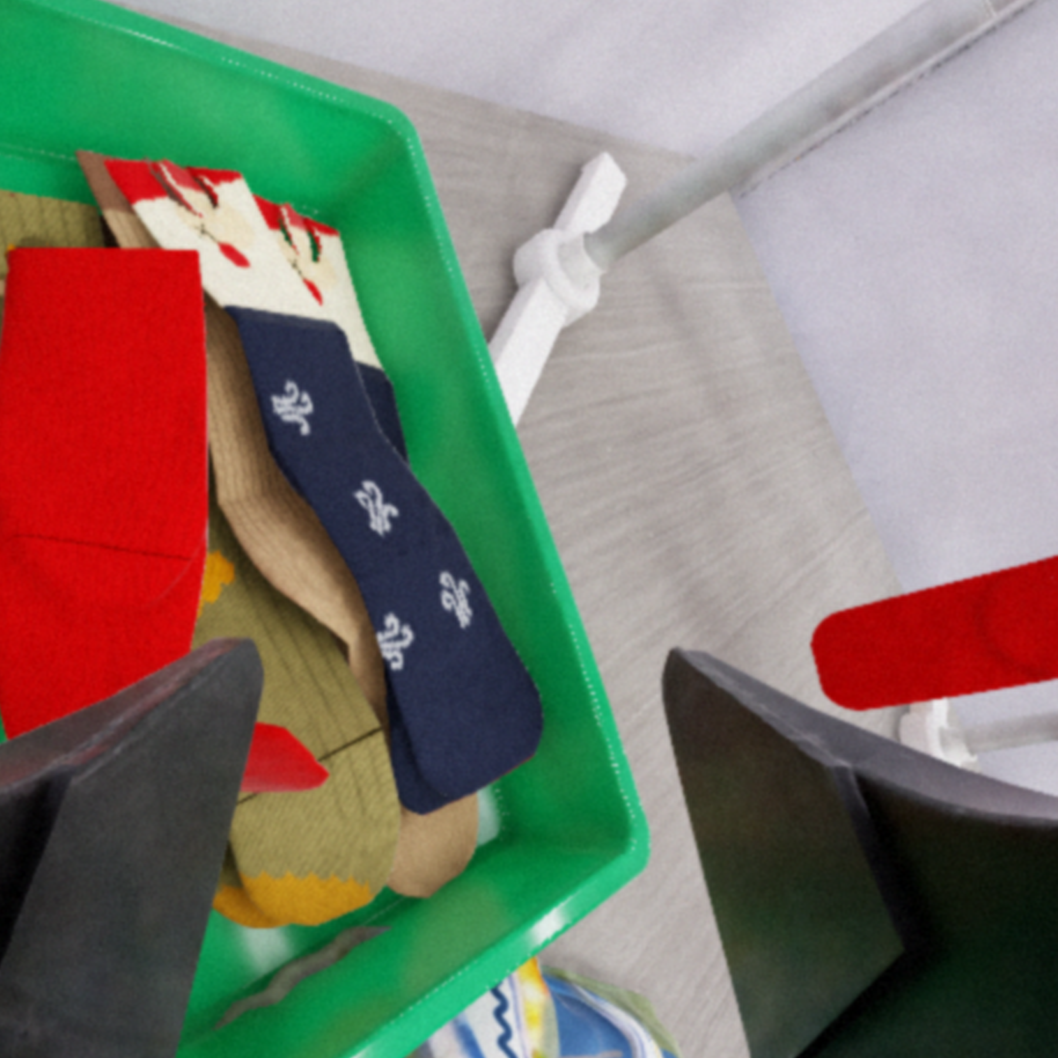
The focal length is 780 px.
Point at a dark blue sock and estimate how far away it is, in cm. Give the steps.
Position in the image: (380, 512)
Edges: (187, 169), (502, 777)
Size in the image = √((502 - 187)² + (777 - 169)²) = 685 px
Real size ≈ 28.8 cm
Depth = focal length × real size / size in the image = 780 × 28.8 / 685 = 32.8 cm
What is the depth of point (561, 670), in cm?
33.8
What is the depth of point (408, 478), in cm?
33.9
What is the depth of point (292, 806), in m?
0.26
